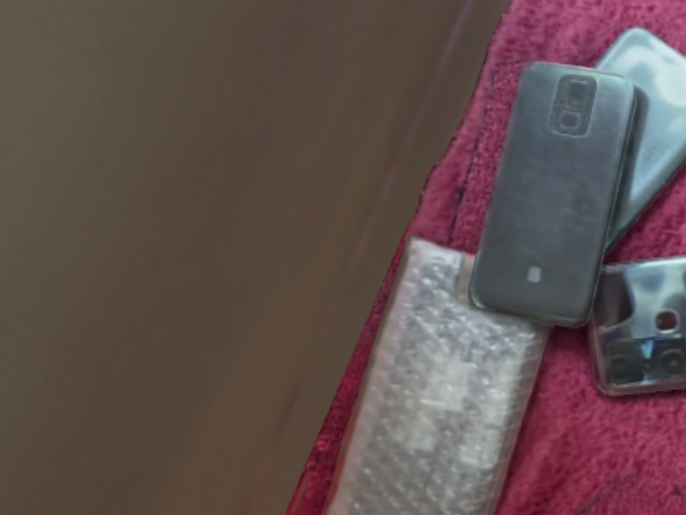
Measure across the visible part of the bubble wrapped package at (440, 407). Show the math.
Real size ≈ 9.3 cm
Opposite edges: (361, 383), (519, 432)
Size in the image = √((519 - 361)² + (432 - 383)²) = 165 px
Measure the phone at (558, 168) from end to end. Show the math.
Real size ≈ 15.5 cm
Opposite edges: (525, 320), (581, 66)
Size in the image = √((581 - 525)² + (320 - 66)²) = 260 px
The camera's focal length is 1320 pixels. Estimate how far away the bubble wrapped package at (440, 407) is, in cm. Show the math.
Distance from the camera = focal length × real size / size in the image = 1320 × 9.3 / 165 = 74.4 cm
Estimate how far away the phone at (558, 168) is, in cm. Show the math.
Distance from the camera = focal length × real size / size in the image = 1320 × 15.5 / 260 = 78.7 cm
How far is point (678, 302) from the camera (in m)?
0.74
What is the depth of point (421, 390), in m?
0.74
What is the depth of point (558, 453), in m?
0.73
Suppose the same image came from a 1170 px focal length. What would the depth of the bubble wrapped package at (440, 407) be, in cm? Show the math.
Distance from the camera = focal length × real size / size in the image = 1170 × 9.3 / 165 = 65.9 cm
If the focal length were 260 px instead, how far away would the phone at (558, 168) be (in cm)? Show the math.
Distance from the camera = focal length × real size / size in the image = 260 × 15.5 / 260 = 15.5 cm
